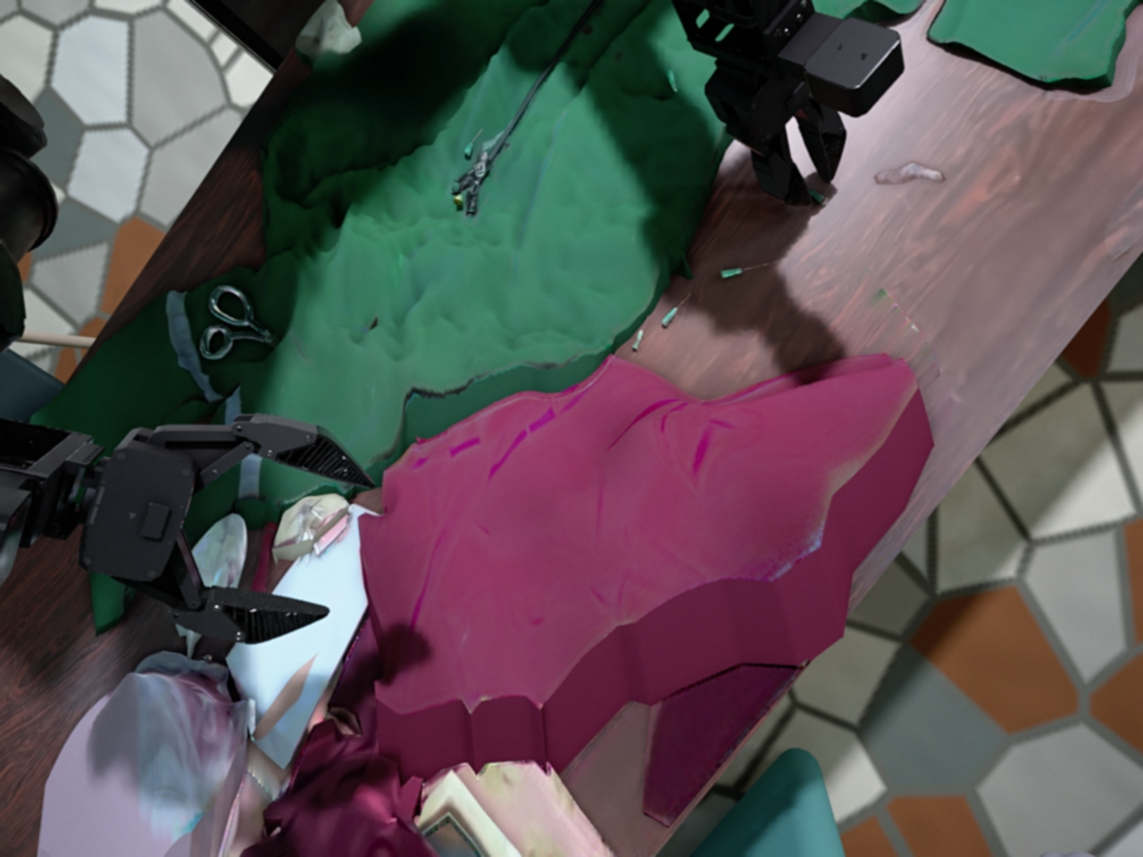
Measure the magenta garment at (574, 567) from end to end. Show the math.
True size ≈ 56.4 cm
Endpoints: (379, 651), (927, 416)
Size in pixels = √((927 - 379)² + (651 - 416)²) = 596 px
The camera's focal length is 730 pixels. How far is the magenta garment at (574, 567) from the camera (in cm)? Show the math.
Depth = focal length × true size / size in pixels = 730 × 56.4 / 596 = 69.1 cm
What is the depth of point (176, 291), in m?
0.864
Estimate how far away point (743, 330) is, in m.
0.718
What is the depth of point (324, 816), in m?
0.747
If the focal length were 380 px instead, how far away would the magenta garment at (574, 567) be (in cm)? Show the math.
Depth = focal length × true size / size in pixels = 380 × 56.4 / 596 = 36.0 cm
